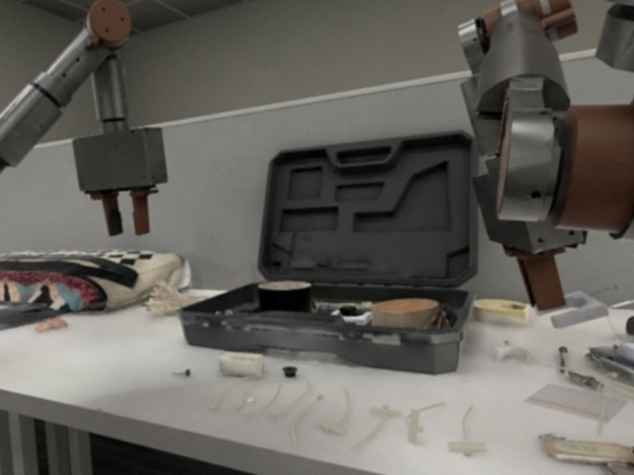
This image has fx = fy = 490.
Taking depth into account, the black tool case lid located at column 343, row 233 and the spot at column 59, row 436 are 49.9 in apart.
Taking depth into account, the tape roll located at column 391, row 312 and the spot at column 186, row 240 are 23.3 in apart.
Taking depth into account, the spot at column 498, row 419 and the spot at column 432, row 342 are 4.1 in apart.
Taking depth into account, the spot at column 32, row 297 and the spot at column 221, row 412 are 27.1 in apart.
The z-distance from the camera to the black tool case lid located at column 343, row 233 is 35.3 in.
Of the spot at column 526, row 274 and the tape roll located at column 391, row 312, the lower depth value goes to the spot at column 526, row 274.
